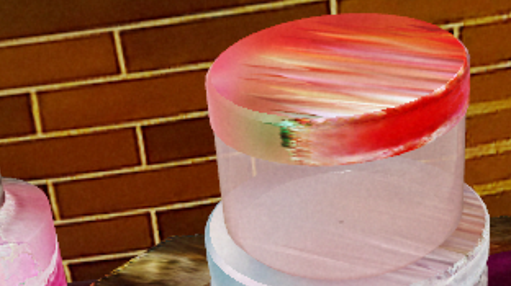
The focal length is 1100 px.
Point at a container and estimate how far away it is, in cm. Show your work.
Pixel: (395, 210)
Edge pixels: (223, 211), (463, 194)
Size in pixels = sqrt((463 - 223)^2 + (211 - 194)^2) = 241 px
Actual size: about 8.2 cm
Depth = focal length * actual size / size in pixels = 1100 * 8.2 / 241 = 37.4 cm
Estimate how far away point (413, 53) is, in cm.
36.9
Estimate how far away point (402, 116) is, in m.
0.34
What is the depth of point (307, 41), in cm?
39.1
